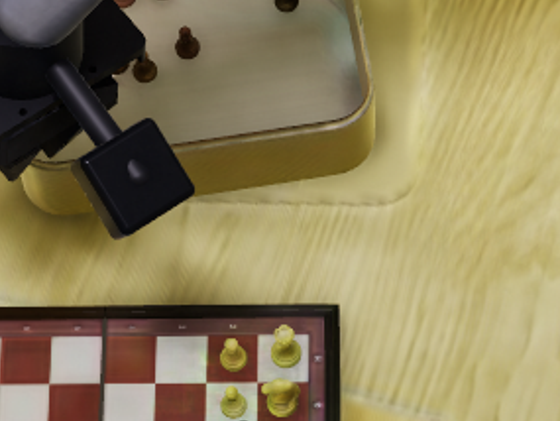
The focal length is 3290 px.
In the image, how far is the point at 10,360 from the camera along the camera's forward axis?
65.05 inches

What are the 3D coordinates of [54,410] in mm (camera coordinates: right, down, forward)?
(-112, 99, 1639)

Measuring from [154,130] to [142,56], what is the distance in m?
0.061

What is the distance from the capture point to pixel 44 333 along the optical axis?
1658 millimetres

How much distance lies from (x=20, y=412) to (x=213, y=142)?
16.7 centimetres

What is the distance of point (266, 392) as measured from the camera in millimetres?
1617

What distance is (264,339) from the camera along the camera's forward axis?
165.1 centimetres

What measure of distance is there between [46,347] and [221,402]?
0.095m

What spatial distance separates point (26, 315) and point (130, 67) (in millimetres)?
160

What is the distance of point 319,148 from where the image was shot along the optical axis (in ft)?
5.523

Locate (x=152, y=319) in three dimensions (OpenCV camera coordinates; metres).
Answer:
(-0.064, 0.055, 1.659)

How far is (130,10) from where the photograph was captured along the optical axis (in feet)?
5.780

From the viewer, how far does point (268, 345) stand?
1.650m

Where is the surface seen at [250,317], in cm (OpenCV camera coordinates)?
(-1.5, 5.4, 165.7)

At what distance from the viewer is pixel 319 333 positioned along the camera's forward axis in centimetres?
165.1

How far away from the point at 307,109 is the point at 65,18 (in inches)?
10.83

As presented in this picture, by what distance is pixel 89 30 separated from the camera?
1556 millimetres

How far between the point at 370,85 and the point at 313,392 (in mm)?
161
